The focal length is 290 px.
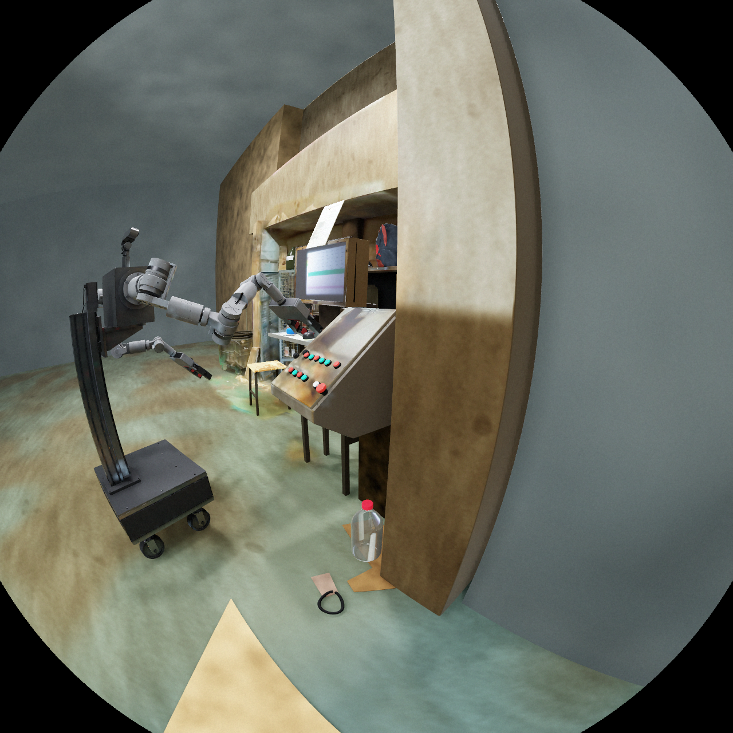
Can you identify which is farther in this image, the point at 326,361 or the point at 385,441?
the point at 385,441

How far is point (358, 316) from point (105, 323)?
1.229 metres

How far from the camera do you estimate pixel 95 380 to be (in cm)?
86.2

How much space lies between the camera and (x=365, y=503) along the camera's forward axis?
3.833ft

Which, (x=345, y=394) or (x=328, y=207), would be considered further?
(x=328, y=207)

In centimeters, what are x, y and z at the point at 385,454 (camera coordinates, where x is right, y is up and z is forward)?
(9.7, -44.6, 142.7)

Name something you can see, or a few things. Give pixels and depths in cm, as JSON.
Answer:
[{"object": "clear bottle", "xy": [366, 521], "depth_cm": 114.5}, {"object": "stool", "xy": [262, 365], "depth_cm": 294.6}, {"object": "boxy monitor", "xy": [319, 264], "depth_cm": 156.2}]

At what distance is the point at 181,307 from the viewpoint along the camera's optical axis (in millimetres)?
826

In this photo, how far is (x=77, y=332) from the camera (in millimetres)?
771

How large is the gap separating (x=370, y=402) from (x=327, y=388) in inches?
7.34

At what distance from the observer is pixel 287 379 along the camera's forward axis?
106.7 cm

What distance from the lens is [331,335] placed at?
115.0 centimetres

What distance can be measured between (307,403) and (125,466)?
1.003 meters

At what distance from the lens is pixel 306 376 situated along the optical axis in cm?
99.8

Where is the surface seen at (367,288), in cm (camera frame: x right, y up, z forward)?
(1.3, 71.6, 263.7)

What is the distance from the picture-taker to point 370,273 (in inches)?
113.14

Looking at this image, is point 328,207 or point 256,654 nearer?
point 256,654

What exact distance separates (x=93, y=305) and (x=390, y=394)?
131.4 cm
